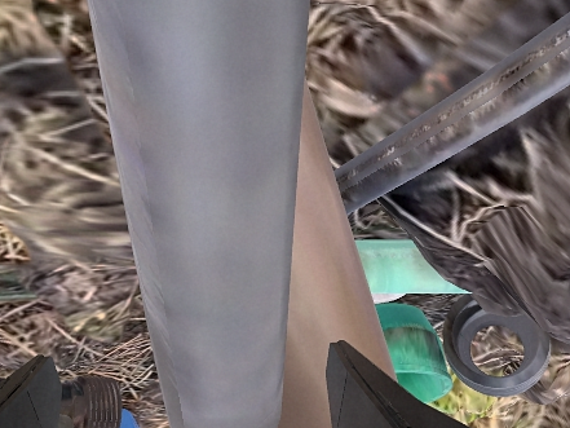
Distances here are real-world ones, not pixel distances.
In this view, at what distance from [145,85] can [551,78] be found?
165 millimetres

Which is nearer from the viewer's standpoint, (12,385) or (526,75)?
(12,385)

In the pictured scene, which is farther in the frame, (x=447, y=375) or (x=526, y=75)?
(x=447, y=375)

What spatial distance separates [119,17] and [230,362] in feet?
0.249

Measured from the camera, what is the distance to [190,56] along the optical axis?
0.089 meters

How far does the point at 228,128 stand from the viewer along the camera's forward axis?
99mm

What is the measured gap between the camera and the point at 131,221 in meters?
0.123

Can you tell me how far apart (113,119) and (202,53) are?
2.3 centimetres

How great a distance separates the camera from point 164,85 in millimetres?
93

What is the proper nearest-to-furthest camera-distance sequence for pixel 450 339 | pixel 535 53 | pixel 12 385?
1. pixel 12 385
2. pixel 535 53
3. pixel 450 339

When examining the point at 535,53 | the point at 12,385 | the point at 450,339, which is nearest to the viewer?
the point at 12,385

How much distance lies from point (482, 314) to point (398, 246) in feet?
0.375

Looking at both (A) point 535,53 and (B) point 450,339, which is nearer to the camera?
(A) point 535,53

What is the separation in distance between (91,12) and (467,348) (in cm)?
40.6

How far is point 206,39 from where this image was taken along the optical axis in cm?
8.8

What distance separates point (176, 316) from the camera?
134 millimetres

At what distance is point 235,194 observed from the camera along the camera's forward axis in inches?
4.30

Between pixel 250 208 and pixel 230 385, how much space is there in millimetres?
51

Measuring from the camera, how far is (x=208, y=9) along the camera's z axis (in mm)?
85

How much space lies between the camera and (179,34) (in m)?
0.087

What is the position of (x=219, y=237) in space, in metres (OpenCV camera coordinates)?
(-0.010, 0.003, 0.115)

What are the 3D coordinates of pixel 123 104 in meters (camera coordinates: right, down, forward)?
(-0.021, -0.015, 0.100)

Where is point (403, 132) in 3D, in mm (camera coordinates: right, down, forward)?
(41, -29, 268)
